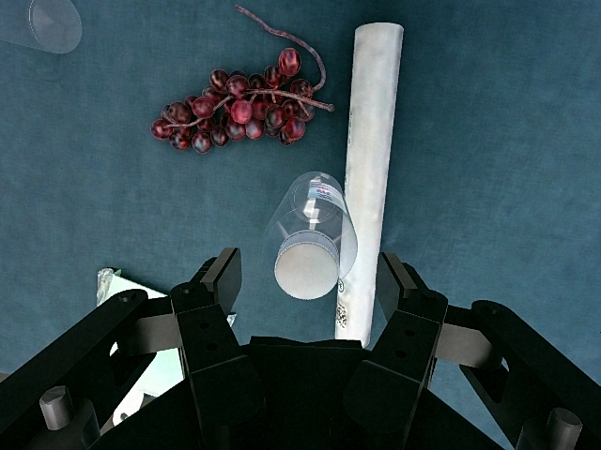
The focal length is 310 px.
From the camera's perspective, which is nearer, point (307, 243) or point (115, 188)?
point (307, 243)

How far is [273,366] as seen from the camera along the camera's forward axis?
0.076 metres

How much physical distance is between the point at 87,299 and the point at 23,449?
0.369 m

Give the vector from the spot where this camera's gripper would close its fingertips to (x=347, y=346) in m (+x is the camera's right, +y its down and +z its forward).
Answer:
(0.009, 0.012, -0.068)

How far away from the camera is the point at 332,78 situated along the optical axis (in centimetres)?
28.6

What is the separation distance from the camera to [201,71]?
288 mm

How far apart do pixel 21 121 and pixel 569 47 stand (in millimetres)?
518

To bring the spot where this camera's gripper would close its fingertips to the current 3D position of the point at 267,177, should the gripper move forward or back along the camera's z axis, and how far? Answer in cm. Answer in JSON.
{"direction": "forward", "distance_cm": 16.4}

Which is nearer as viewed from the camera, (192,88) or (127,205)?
(192,88)

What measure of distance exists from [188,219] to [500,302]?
0.361 m

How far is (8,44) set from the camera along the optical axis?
0.287m

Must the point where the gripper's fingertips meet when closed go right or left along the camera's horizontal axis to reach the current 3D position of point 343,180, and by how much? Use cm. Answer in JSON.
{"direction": "right", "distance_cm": 4.0}

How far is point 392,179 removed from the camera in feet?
1.025

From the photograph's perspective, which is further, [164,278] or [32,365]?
[164,278]

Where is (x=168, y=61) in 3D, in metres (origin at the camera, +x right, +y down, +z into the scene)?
(-0.122, -0.152, 0.287)

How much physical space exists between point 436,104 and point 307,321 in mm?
268

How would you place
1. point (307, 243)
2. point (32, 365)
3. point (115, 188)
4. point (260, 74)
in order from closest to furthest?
1. point (32, 365)
2. point (307, 243)
3. point (260, 74)
4. point (115, 188)

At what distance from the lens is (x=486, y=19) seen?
267 mm

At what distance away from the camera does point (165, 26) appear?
278 mm

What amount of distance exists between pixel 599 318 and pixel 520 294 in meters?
0.098

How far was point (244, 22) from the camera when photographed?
0.274 meters

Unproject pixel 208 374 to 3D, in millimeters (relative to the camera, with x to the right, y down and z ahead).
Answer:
(-18, 30, 62)

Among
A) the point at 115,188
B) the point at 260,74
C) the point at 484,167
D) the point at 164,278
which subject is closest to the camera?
the point at 260,74

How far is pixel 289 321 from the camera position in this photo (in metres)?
0.369

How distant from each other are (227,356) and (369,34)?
0.846 ft

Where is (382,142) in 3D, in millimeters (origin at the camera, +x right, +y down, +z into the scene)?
(71, -71, 266)

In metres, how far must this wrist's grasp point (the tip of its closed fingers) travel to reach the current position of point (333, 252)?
0.015
